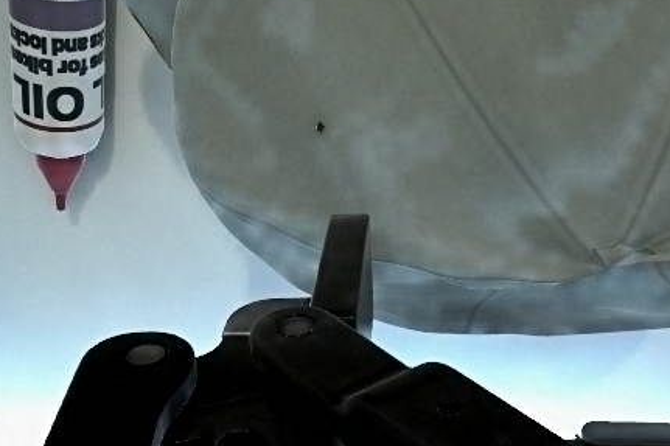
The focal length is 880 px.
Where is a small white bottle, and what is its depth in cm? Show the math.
Location: (66, 30)
Endpoints: (11, 69), (103, 64)
Size in pixels = √((103 − 11)² + (69 − 64)²) = 92 px
Physical size ≈ 4.0 cm
Distance = focal length × physical size ÷ size in pixels = 880 × 4.0 ÷ 92 = 38.3 cm
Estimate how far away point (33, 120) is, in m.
0.41
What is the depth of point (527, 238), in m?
0.17
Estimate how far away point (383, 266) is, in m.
0.19
